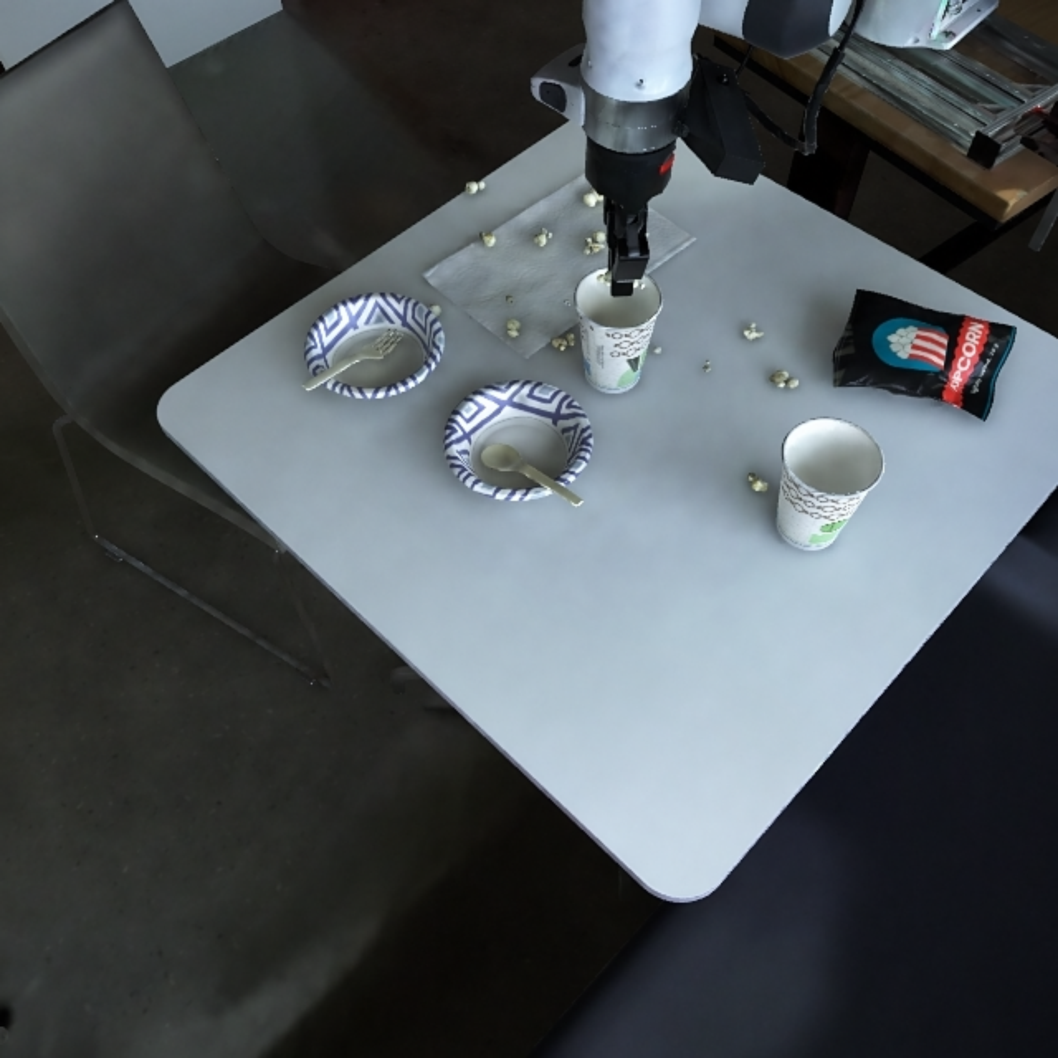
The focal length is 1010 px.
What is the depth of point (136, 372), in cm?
152.9
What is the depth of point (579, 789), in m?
0.851
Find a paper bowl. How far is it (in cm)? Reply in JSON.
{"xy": [496, 407], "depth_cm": 105.4}
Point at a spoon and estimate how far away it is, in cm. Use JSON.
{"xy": [505, 453], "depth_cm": 103.8}
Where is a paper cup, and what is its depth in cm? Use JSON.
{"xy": [829, 458], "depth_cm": 95.3}
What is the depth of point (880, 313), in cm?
107.3
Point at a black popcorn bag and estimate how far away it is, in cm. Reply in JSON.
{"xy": [895, 362], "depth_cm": 104.9}
